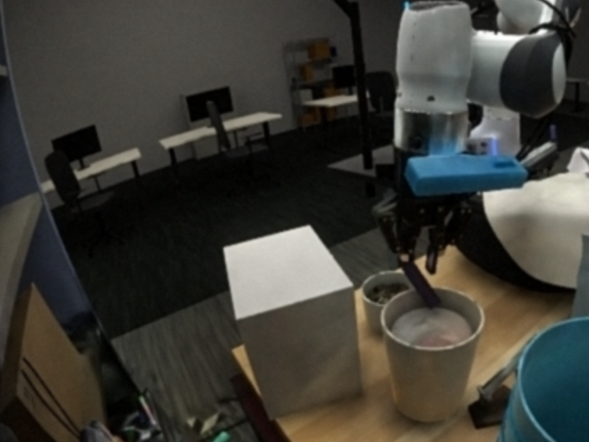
distance camera the white carton @ 292,357
approx. 369 millimetres
Please determine how far apart the white carton @ 292,357 and the beige cup @ 421,373 are.
approx. 129 millimetres
Hey, which is nearer the camera, the surface at 52,291 or the beige cup @ 421,373?
the beige cup @ 421,373
Please report the distance between the lens and the surface at 396,384.
approx. 351 millimetres
